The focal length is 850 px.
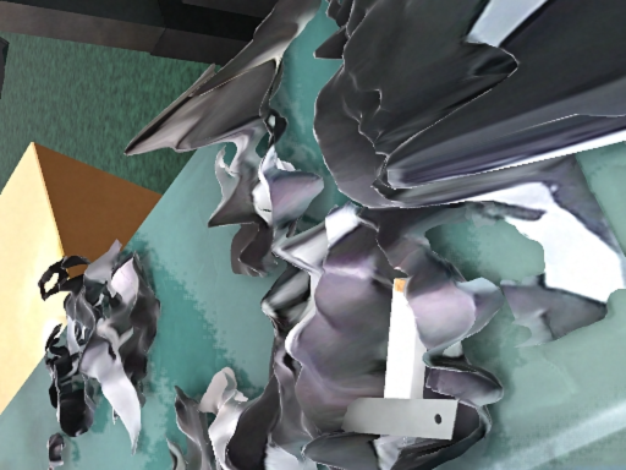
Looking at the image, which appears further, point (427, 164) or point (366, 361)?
point (366, 361)

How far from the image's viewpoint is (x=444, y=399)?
1.274 ft

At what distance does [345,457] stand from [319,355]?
0.053m

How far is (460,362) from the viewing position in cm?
37.8

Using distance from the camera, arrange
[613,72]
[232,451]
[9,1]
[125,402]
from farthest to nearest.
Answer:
[9,1], [125,402], [232,451], [613,72]

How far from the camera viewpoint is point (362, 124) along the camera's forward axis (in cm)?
38.2

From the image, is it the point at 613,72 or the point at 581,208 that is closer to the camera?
the point at 613,72

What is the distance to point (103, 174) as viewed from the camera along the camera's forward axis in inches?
60.90

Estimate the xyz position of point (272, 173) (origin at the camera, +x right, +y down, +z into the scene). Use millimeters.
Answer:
(-24, -36, 489)

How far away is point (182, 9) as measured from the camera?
103.2 centimetres

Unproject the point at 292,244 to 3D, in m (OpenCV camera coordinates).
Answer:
(-0.011, 0.005, 0.466)

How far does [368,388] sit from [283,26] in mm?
218

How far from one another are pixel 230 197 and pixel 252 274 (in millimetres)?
50

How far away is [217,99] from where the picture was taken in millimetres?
522

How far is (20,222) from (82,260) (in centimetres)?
75.8

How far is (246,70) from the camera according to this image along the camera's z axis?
0.509 m

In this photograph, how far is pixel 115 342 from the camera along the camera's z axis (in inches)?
27.01
